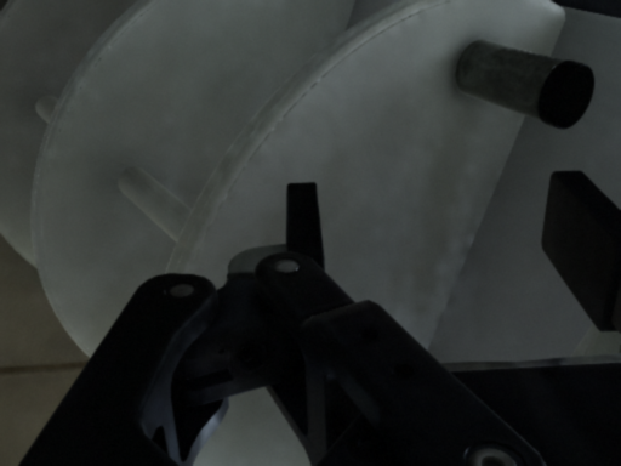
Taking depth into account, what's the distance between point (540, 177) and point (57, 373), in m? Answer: 0.890 m
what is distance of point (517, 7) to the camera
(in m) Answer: 0.533 m
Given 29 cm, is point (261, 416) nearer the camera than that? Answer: no
